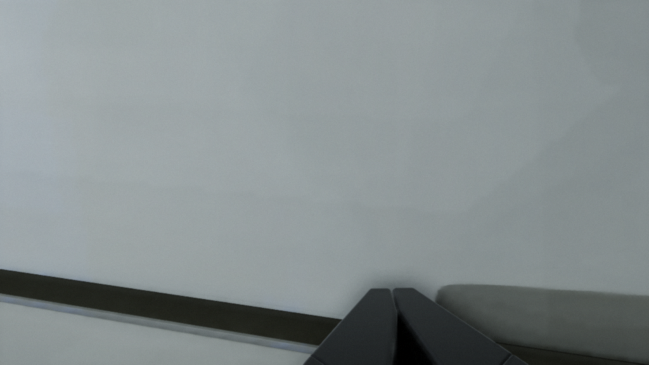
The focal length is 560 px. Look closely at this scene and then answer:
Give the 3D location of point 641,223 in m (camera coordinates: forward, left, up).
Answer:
(0.097, -0.055, -0.007)

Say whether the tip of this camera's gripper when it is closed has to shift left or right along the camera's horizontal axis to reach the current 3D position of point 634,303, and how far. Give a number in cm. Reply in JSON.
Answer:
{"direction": "right", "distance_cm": 4.3}

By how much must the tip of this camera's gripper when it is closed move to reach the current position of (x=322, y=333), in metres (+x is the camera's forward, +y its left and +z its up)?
(0.033, 0.013, -0.012)

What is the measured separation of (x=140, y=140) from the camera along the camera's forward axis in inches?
4.73

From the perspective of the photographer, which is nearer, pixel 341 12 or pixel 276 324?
pixel 341 12

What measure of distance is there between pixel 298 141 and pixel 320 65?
1.5cm

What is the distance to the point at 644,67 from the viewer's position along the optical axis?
0.092 meters

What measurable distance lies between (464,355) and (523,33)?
5.5 cm

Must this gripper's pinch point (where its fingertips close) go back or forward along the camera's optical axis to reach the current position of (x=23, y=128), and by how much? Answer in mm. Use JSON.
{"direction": "forward", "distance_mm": 19}

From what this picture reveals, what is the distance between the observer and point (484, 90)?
3.90 inches

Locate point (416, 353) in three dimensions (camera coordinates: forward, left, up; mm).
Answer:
(81, -13, -25)

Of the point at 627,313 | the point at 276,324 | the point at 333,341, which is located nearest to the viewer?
the point at 333,341

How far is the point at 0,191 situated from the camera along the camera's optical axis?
0.133 metres

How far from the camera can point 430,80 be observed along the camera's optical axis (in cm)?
10.1

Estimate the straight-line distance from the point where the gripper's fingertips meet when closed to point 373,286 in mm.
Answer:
7

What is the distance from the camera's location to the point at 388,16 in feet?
0.330

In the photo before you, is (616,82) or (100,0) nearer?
(616,82)

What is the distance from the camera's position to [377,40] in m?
0.102

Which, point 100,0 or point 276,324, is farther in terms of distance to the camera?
point 276,324

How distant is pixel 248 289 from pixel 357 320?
4.0cm

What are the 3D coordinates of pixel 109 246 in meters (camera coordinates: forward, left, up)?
(0.128, 0.049, -0.015)

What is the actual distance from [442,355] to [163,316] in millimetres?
97

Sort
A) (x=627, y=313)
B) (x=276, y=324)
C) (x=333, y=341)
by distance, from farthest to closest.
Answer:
(x=276, y=324) > (x=627, y=313) > (x=333, y=341)

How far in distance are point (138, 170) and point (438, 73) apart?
0.067m

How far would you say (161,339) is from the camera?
0.389ft

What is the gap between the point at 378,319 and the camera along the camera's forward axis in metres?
0.088

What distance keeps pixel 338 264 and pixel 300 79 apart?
0.124ft
